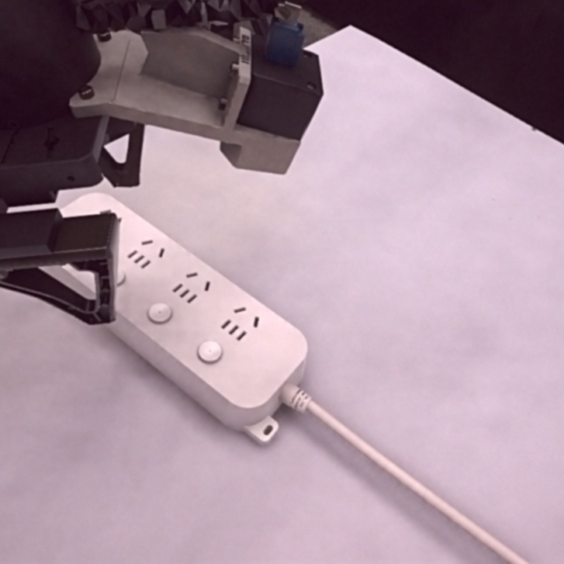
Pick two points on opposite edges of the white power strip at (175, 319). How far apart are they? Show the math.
Physical size ≈ 7.4 cm
Edges: (147, 360), (213, 268)
Size in pixels = sqrt((213 - 147)^2 + (360 - 268)^2) = 113 px
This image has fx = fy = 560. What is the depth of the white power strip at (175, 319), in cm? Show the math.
Distance = focal length * physical size / size in pixels = 560 * 7.4 / 113 = 36.7 cm
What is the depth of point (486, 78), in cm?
166.1
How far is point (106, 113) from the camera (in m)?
0.21
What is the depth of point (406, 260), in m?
0.45
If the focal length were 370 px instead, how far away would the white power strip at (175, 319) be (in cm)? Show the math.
Distance = focal length * physical size / size in pixels = 370 * 7.4 / 113 = 24.2 cm
